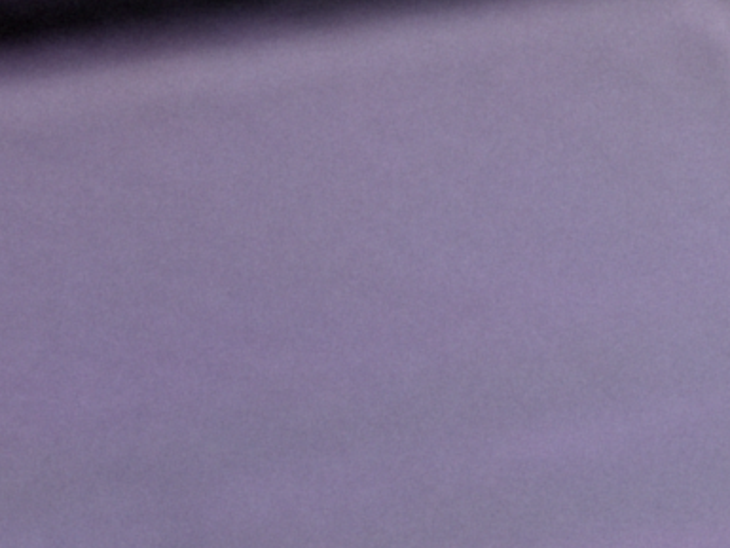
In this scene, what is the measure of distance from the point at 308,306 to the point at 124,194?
0.022 meters

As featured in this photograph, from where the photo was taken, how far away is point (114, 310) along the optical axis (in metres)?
0.409

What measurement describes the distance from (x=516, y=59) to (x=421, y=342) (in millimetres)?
36

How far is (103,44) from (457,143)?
38mm

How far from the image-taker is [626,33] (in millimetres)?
431

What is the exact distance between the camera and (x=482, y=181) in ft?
1.379

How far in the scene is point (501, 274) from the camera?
16.31 inches

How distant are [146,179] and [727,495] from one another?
0.217 feet

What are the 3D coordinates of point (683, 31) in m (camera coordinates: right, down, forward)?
(0.033, -0.025, 0.432)

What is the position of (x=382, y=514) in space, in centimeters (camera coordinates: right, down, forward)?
(0.2, 2.3, 39.9)

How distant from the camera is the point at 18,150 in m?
0.419

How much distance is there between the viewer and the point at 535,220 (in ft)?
1.371

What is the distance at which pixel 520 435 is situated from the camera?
0.404 m

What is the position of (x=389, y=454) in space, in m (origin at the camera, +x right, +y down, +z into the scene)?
(0.002, 0.017, 0.402)

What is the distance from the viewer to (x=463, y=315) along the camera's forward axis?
1.349 ft

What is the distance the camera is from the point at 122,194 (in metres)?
0.417
